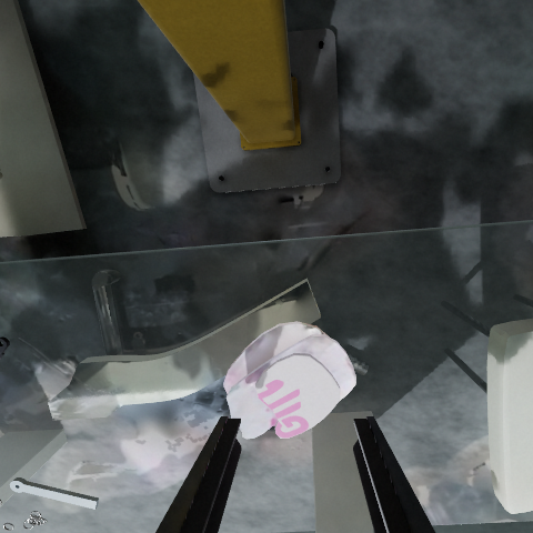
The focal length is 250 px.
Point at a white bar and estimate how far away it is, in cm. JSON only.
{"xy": [87, 500], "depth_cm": 19.4}
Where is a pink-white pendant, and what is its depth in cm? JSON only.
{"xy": [333, 358], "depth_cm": 16.2}
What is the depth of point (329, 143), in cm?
81.8
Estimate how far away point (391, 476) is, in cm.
10.8
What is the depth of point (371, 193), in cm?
88.0
